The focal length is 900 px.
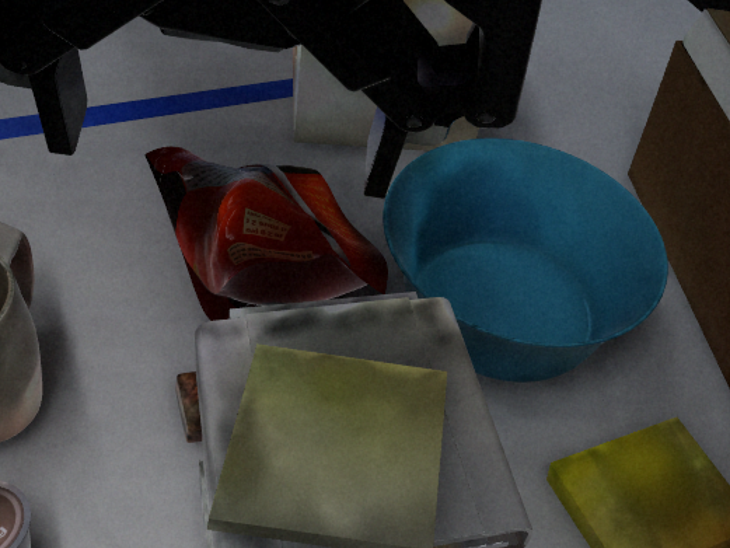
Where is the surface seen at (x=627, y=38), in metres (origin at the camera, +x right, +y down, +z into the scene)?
(0.250, -0.225, 0.855)

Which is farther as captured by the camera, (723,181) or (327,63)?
(723,181)

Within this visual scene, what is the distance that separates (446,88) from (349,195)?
0.419m

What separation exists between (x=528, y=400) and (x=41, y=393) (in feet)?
0.920

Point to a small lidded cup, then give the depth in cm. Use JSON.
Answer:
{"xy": [0, 541], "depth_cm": 40.0}

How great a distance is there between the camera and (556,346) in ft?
1.606

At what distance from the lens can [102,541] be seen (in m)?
0.455

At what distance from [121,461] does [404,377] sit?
0.205 metres

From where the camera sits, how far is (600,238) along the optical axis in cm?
59.9

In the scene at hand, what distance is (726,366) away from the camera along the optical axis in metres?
0.573

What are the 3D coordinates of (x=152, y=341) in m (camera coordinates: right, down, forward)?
(-0.128, 0.040, 0.544)

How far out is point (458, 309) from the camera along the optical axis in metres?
0.587

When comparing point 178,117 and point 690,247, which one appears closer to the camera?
point 690,247

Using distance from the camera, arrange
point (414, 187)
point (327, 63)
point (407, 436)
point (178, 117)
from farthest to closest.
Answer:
point (178, 117)
point (414, 187)
point (407, 436)
point (327, 63)

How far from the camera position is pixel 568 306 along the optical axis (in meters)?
0.601

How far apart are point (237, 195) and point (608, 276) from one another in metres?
0.248

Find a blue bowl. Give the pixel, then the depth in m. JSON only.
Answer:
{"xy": [576, 285], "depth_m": 0.615}

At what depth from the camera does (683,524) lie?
48.4cm

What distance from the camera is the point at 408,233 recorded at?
580 millimetres

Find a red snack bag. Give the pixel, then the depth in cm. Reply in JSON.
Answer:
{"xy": [252, 244], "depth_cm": 50.7}
